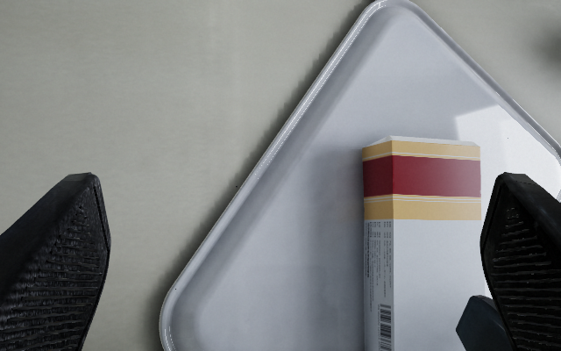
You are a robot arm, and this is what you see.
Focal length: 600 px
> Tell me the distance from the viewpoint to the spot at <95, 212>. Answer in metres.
Looks like 0.128 metres.
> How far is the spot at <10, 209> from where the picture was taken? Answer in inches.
Close to 11.2 inches.
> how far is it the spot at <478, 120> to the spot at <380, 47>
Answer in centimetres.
About 8.1 centimetres, straight-line.
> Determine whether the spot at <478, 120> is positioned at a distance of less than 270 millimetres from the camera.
Nope
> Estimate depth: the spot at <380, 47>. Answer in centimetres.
The camera is 36.1 centimetres from the spot at <380, 47>.
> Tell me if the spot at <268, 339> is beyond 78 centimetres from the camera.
Nope
